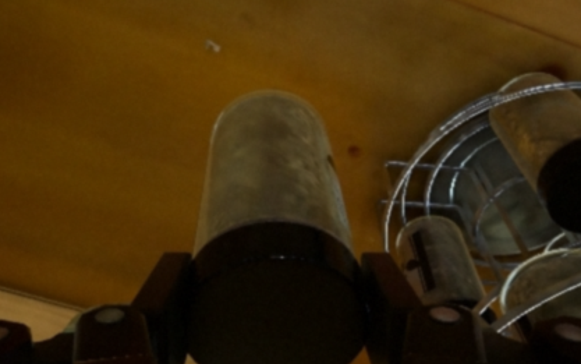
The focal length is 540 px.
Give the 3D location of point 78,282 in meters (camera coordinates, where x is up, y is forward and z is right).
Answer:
(-0.077, 0.410, -0.162)

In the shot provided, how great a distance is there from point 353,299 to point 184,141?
0.24 metres

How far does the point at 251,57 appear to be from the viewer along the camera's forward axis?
316mm

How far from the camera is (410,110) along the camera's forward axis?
1.091ft

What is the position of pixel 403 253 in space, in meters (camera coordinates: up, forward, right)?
(-0.044, 0.343, 0.071)

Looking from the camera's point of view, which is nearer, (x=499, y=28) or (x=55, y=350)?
(x=55, y=350)

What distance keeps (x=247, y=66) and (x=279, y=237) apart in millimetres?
218

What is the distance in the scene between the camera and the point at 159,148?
348mm

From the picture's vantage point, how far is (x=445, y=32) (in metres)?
0.31

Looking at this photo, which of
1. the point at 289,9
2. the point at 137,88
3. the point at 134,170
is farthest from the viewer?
the point at 134,170

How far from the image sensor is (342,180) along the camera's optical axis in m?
0.36

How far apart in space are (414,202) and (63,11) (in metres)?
0.24

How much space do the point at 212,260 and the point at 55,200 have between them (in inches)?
11.49

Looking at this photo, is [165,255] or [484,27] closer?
[165,255]

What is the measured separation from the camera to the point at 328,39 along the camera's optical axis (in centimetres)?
31.0

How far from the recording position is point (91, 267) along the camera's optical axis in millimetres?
401

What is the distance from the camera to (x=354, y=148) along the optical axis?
347 mm
